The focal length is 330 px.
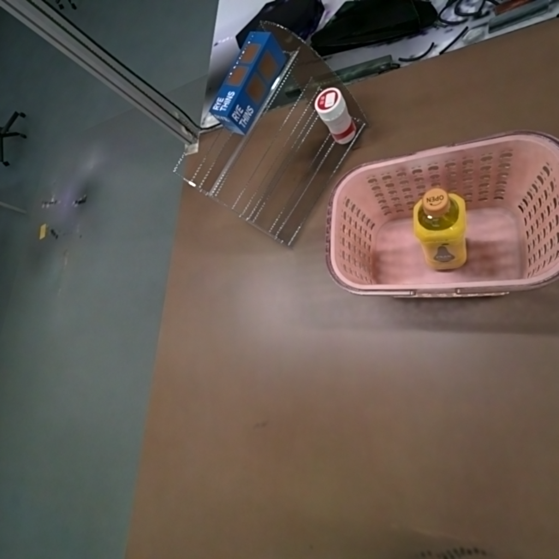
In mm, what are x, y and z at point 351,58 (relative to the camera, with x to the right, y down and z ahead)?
(169, -522, 779)

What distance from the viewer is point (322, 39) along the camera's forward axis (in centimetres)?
78.5

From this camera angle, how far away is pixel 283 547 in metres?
0.598

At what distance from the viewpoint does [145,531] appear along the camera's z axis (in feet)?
2.467

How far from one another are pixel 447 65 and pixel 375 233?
0.369 m

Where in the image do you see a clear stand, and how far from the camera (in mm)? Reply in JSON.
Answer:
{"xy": [222, 156], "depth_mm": 645}

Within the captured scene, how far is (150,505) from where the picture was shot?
76.1 cm

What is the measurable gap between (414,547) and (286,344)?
1.246ft

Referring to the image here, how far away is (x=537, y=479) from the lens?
17.90 inches

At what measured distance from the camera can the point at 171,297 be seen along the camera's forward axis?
884 millimetres

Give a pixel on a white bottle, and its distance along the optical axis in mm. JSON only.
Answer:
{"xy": [342, 135], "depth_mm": 676}

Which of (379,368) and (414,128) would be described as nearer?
(379,368)

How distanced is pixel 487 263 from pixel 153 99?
0.842 m

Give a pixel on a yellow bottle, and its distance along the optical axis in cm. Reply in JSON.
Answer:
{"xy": [438, 248], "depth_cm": 47.0}

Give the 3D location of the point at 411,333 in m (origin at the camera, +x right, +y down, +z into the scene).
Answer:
(0.229, 0.095, 0.575)

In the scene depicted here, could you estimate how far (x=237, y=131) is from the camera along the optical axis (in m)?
0.631

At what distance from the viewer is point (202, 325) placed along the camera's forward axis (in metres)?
0.809

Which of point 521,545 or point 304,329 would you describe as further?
point 304,329

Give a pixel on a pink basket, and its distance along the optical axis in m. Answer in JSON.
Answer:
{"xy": [494, 248], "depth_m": 0.540}

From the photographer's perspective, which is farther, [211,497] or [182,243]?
[182,243]

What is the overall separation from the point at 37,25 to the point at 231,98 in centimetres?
41.7
